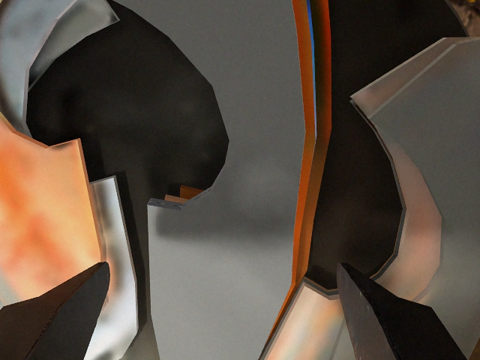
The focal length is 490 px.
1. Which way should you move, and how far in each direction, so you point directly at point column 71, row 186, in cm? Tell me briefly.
Approximately 5.0 centimeters left and 1.5 centimeters up.
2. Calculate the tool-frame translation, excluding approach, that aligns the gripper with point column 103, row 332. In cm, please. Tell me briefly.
It needs 4.5 centimeters left and 4.2 centimeters down.
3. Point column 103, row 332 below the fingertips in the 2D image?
Yes.
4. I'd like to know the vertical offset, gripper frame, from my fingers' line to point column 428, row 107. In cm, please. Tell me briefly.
Shift 4.1 centimeters up to line up.
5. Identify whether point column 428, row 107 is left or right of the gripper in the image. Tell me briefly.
Point column 428, row 107? right.
